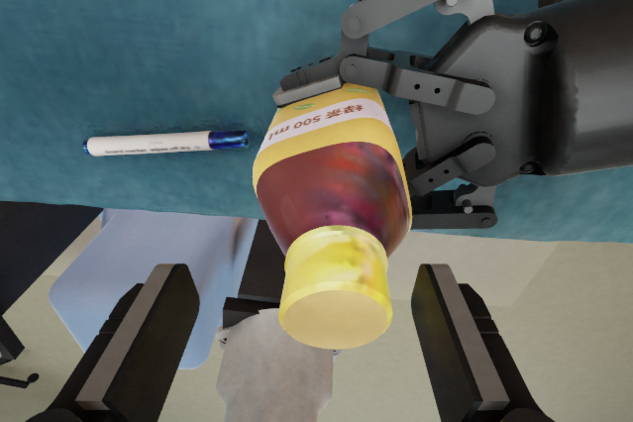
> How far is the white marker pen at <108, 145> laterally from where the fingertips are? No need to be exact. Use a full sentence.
The lateral move that lines the hand up with the white marker pen at <108, 145> is 7 inches to the left.
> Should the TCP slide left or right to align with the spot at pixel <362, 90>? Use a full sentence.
The spot at pixel <362, 90> is positioned to the gripper's right.
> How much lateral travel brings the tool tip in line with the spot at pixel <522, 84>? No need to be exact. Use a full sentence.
For the fingers to line up with the spot at pixel <522, 84>, the hand should shift 4 inches to the right.
